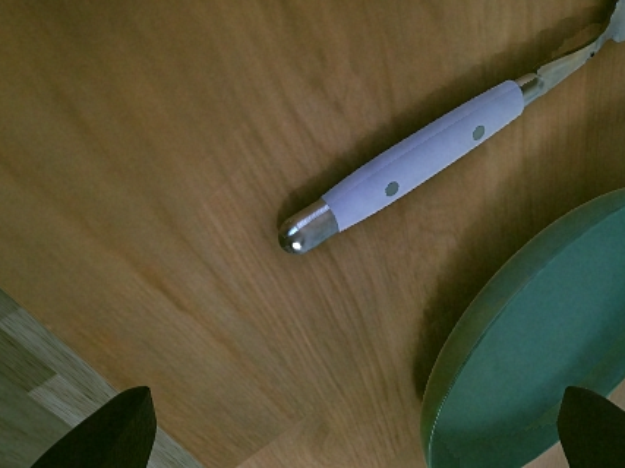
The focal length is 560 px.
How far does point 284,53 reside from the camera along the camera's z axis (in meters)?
0.14

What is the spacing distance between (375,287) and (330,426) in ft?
0.25

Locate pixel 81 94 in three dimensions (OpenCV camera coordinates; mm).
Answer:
(-50, -30, 122)

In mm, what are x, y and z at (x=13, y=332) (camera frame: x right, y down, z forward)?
(-622, 206, 1192)

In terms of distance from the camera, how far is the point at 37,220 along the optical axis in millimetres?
132

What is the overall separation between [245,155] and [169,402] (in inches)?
3.54

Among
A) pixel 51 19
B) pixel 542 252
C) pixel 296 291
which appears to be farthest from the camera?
pixel 542 252

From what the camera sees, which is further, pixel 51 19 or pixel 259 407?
pixel 259 407

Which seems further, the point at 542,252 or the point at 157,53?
the point at 542,252

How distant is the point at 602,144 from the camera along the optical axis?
0.24 metres

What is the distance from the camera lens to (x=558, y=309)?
0.968 feet

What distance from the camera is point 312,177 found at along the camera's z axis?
0.548 ft

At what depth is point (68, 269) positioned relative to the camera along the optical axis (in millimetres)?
143

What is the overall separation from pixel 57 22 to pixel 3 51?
12 mm

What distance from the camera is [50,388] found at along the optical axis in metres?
1.32

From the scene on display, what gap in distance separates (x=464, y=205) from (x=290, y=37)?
10.4cm

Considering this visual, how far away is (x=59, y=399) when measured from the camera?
1.35 metres

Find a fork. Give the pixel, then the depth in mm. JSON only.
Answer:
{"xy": [376, 192], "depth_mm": 169}
